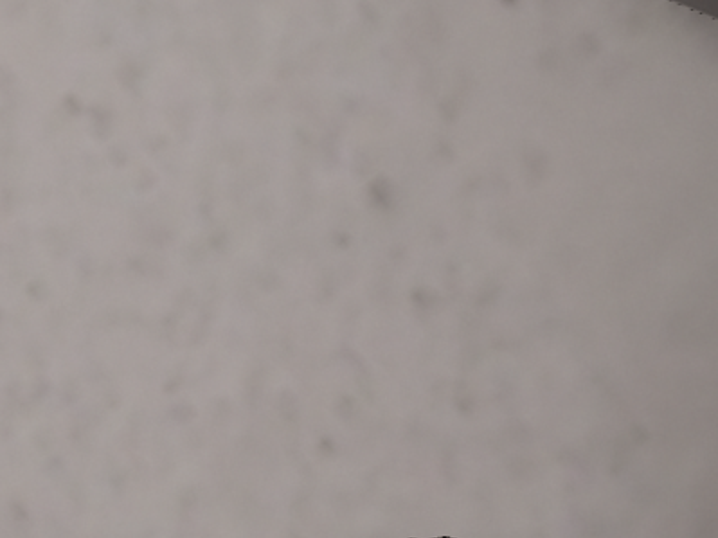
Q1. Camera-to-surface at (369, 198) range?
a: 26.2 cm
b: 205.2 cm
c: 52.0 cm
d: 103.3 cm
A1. a

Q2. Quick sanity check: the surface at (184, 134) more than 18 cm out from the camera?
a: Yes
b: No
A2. a

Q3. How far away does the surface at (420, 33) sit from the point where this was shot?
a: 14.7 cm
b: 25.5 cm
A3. b

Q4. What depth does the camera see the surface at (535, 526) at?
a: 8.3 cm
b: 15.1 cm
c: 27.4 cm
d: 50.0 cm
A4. c

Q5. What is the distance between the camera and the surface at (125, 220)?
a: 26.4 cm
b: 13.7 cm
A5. a

